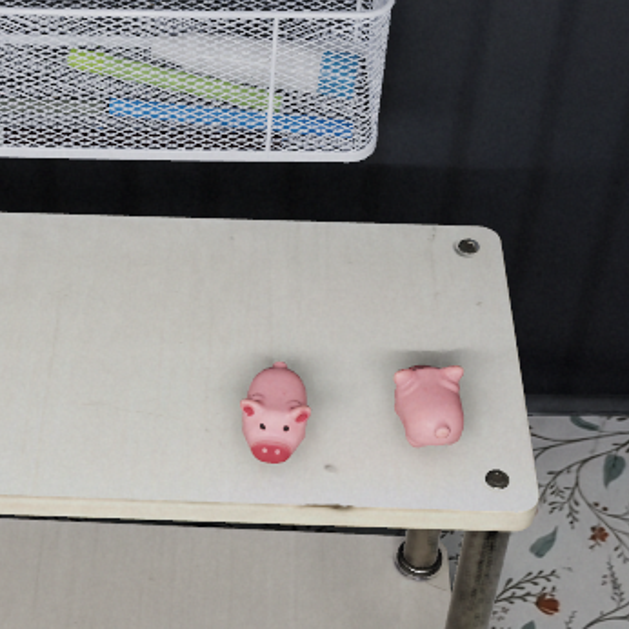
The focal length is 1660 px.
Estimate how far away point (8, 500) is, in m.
0.781
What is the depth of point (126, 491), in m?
0.780
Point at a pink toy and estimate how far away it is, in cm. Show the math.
Location: (420, 386)
Endpoints: (428, 365), (428, 445)
Size in pixels = 445 − 365 = 80 px
Real size ≈ 3.9 cm
Distance = focal length × real size ÷ size in pixels = 1660 × 3.9 ÷ 80 = 80.9 cm
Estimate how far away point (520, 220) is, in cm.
118.6
